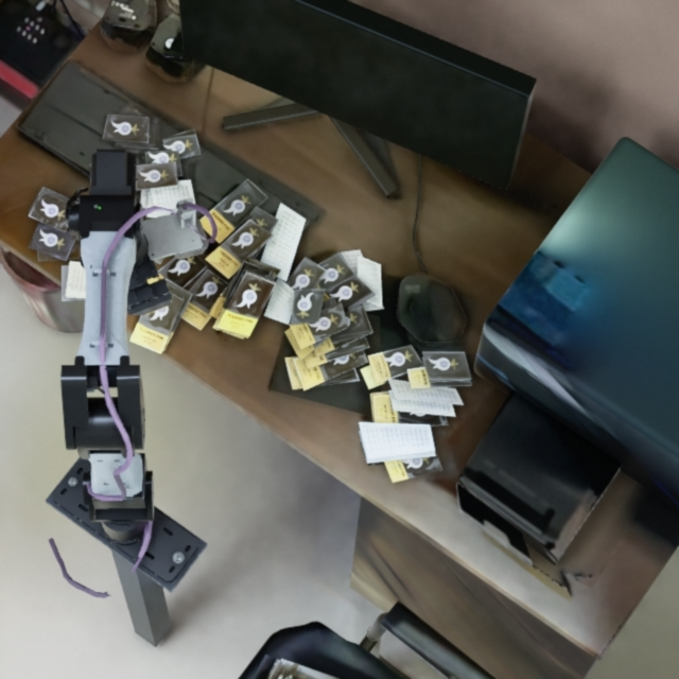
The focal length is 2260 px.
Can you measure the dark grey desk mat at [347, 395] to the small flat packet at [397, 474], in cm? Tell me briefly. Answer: roughly 13 cm
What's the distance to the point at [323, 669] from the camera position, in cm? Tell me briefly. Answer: About 324 cm from the camera.
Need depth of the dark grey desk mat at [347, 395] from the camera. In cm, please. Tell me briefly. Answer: 308 cm or so.
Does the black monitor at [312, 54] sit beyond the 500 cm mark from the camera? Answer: No
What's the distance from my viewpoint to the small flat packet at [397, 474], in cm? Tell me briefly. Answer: Roughly 304 cm from the viewpoint.
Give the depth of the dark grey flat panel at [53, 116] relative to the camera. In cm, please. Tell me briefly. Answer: Approximately 319 cm.
